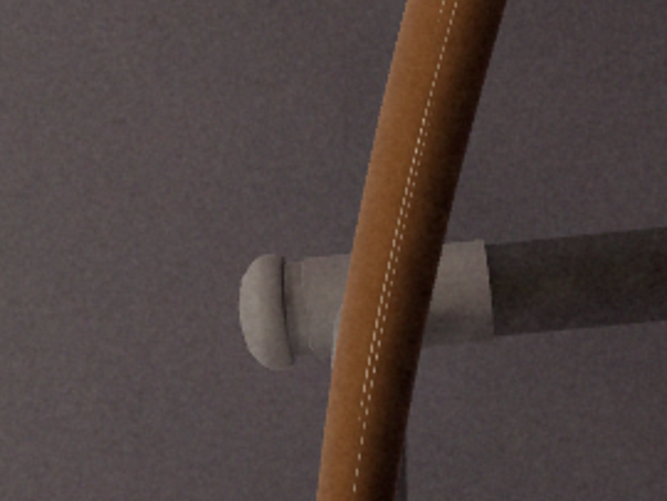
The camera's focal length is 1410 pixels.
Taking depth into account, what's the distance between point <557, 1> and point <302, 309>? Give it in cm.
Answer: Around 31.6 centimeters, point to point.
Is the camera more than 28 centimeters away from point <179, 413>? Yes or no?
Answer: Yes.
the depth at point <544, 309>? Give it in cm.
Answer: Roughly 33.8 centimeters from the viewpoint.
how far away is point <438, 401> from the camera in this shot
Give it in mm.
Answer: I'd say 572 millimeters.
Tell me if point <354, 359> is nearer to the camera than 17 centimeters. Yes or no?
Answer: Yes.
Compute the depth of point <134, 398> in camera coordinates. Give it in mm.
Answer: 588 millimeters.
